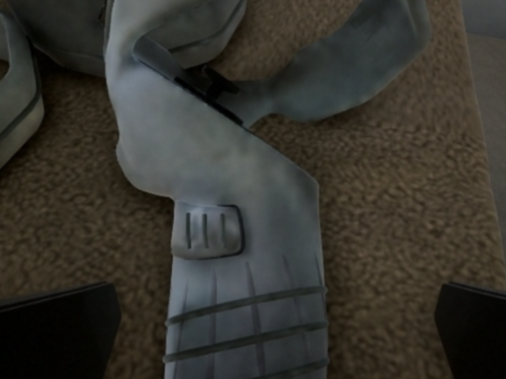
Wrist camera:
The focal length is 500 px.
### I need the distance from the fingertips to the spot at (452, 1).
18.8 centimetres

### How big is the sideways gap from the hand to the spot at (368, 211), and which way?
right: 3.0 centimetres

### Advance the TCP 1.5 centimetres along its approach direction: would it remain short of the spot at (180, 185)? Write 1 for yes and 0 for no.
1

